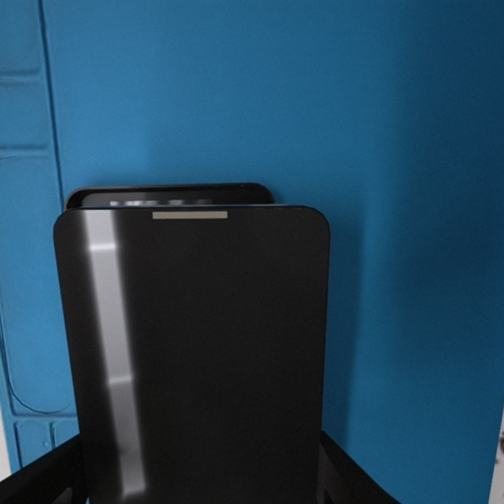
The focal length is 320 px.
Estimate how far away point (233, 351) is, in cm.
8.6
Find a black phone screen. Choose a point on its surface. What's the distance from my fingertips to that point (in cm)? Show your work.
Where the fingertips would meet: at (204, 446), depth ~ 10.1 cm
Black phone screen: at (197, 384), depth ~ 8.8 cm
Ahead = object depth - fingertip depth = 8.8 - 10.1 = -1.3 cm
Right of the fingertips ~ 0.0 cm
Down from the fingertips ~ -2.5 cm
Distance = sqrt(ahead**2 + right**2 + down**2) = sqrt((-1.3)**2 + 0.0**2 + (-2.5)**2) = 2.8 cm
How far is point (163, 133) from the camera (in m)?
0.112
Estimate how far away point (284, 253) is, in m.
0.080
